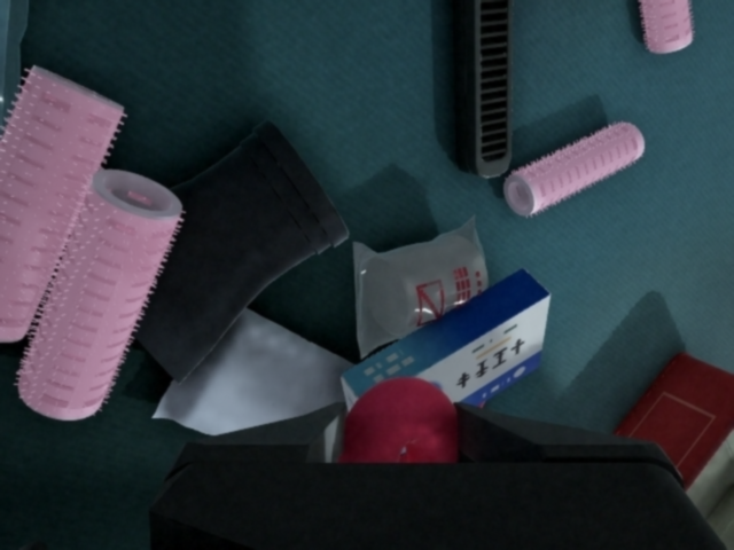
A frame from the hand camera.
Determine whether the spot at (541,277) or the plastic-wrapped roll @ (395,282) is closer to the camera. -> The plastic-wrapped roll @ (395,282)
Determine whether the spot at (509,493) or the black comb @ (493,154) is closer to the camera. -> The spot at (509,493)
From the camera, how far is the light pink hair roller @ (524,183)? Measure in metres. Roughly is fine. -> Approx. 0.33 m
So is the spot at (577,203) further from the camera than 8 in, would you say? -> Yes
